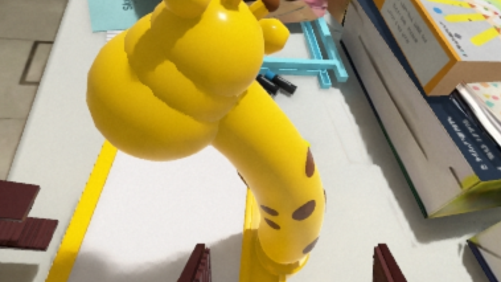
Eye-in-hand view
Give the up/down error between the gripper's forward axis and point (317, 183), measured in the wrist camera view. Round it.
Up: 3 cm.
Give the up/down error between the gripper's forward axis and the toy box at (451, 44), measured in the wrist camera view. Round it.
Up: 10 cm.
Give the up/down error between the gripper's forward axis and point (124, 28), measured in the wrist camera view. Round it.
Up: 11 cm.
